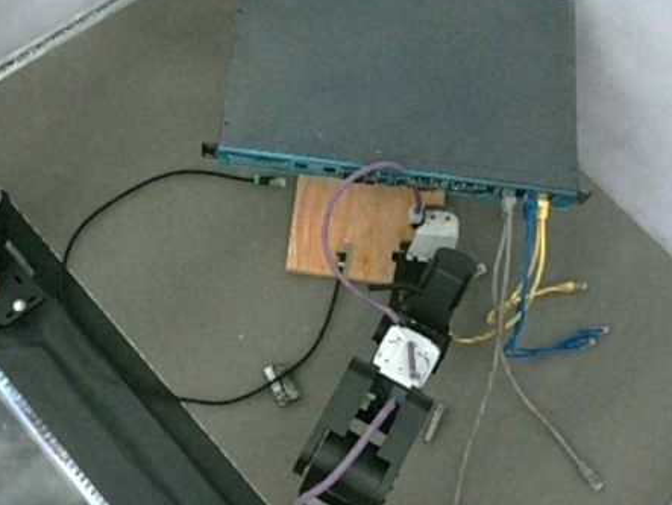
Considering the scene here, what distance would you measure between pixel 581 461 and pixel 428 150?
49.5 cm

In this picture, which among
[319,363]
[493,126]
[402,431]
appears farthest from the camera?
[319,363]

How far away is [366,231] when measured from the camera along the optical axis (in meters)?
1.535

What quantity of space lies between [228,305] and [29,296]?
0.268 metres

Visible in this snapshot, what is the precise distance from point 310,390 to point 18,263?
0.436 meters

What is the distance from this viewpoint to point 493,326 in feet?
4.941

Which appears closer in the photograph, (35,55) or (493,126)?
(493,126)

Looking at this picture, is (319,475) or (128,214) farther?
(128,214)

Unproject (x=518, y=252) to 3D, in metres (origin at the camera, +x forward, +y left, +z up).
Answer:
(1.558, -0.274, 0.000)

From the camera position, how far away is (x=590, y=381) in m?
1.486

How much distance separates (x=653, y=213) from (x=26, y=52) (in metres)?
1.016

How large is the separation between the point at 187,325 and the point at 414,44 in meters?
0.502

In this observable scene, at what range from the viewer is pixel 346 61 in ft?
4.230

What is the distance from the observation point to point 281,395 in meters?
1.427

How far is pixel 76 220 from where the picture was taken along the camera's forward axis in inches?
59.62

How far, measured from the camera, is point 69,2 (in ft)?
5.504

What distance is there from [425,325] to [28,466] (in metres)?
0.549

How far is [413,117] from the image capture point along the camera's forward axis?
1274mm

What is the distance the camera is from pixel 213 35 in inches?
65.53

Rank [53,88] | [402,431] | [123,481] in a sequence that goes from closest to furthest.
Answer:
[402,431] → [123,481] → [53,88]

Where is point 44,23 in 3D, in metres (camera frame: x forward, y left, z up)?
(1.676, 0.467, 0.368)

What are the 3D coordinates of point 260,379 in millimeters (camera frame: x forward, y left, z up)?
(1444, 103, -174)

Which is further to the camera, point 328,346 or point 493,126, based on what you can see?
point 328,346
